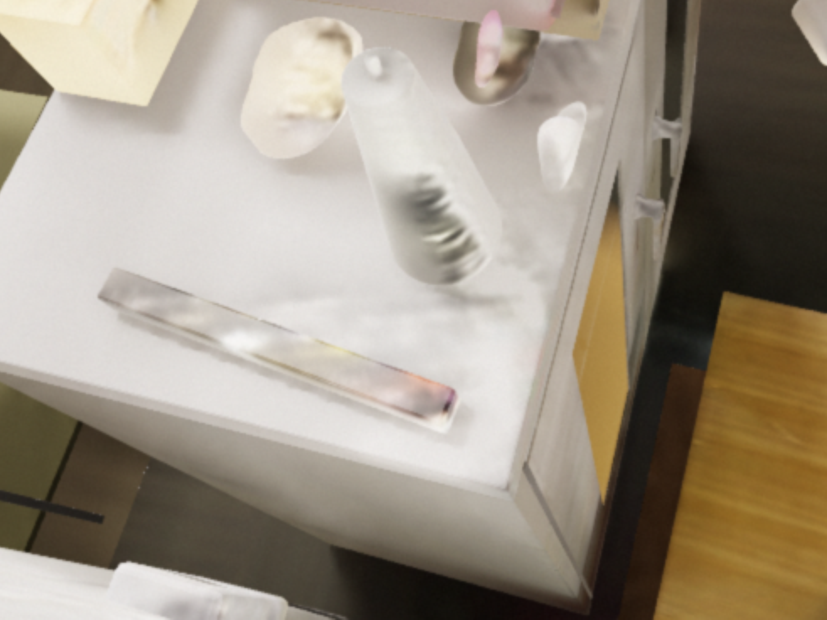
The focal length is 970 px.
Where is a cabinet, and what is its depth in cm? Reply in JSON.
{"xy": [598, 406], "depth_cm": 113.8}
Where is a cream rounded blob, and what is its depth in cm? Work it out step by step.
Pixel: (277, 117)
Opposite edges: (281, 158), (318, 17)
Apparent span = √((318 - 281)² + (158 - 17)²) = 146 px
Actual span ≈ 11.0 cm
Distance = focal length · actual span / apparent span = 970 · 11.0 / 146 = 73.1 cm
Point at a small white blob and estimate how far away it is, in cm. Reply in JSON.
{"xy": [565, 135], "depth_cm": 65.1}
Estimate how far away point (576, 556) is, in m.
1.173
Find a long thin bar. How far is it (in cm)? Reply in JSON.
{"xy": [425, 398], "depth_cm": 62.2}
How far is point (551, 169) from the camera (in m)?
0.668
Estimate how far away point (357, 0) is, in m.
0.640
